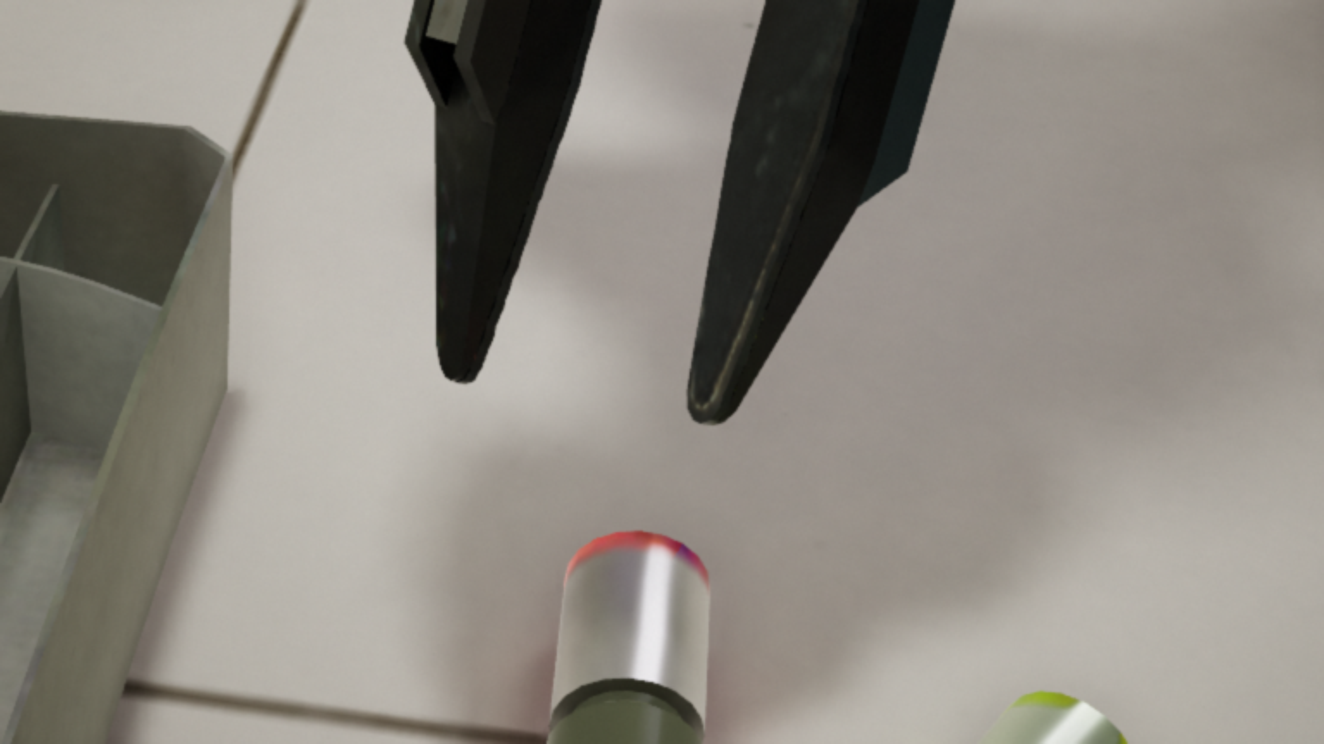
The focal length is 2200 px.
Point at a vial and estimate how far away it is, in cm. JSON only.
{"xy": [657, 670], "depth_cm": 27.2}
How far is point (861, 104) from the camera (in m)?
0.24
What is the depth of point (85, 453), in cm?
31.4
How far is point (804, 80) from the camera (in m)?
0.25
